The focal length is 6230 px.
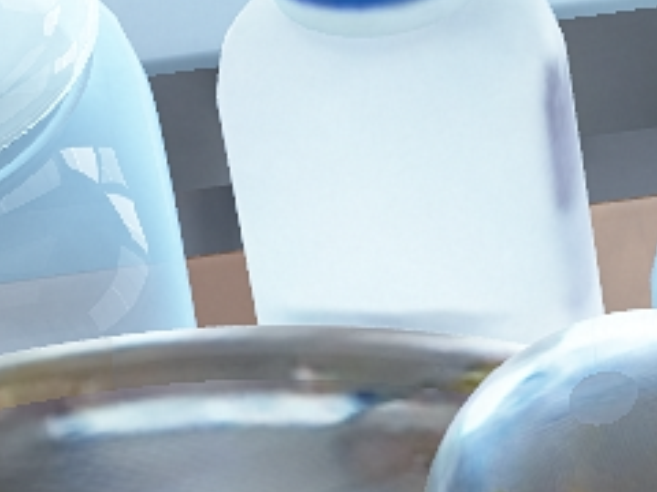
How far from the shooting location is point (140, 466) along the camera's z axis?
932 mm

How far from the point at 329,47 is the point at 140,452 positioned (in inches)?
2.71

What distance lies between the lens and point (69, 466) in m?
0.931

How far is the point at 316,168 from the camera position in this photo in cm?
94.4

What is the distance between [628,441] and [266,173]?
106 millimetres

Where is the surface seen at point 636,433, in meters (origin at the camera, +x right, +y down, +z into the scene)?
(0.043, 0.026, 0.867)

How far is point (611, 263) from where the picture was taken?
3.601 feet

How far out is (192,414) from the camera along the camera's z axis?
92.7 cm

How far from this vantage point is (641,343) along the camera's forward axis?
880 millimetres

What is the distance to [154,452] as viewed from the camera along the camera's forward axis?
93.0 centimetres

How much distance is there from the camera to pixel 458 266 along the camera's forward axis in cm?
95.3

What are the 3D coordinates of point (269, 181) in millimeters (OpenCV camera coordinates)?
(-9, -10, 952)

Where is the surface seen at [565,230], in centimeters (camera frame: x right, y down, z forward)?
(3.7, -0.2, 96.6)

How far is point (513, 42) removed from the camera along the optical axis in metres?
0.948

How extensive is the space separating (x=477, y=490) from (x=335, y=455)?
5.5 cm
